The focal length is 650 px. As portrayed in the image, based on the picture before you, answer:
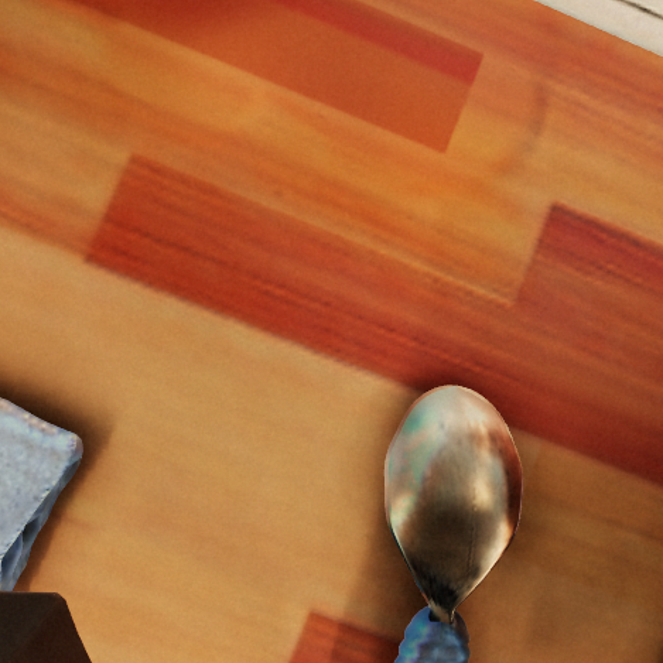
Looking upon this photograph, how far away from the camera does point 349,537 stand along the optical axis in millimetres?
161

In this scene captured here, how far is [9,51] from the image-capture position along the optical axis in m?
0.17

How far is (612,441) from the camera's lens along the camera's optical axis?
6.17 inches

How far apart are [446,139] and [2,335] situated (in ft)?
0.39

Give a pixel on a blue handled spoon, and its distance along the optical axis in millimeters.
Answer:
(437, 462), 145 millimeters

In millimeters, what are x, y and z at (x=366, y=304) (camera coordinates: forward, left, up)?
(164, -11, 7)

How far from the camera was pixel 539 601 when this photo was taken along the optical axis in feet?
0.51

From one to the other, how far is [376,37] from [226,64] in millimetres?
39

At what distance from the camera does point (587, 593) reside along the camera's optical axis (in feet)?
0.51

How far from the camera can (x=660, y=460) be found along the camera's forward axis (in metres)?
0.15

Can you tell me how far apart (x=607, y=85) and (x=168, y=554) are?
163 millimetres

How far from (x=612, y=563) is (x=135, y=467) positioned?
0.12 meters

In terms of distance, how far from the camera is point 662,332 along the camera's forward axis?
15.7 centimetres

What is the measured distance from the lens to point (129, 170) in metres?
0.17

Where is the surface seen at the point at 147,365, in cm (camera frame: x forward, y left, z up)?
(16.7, 4.3, -0.8)
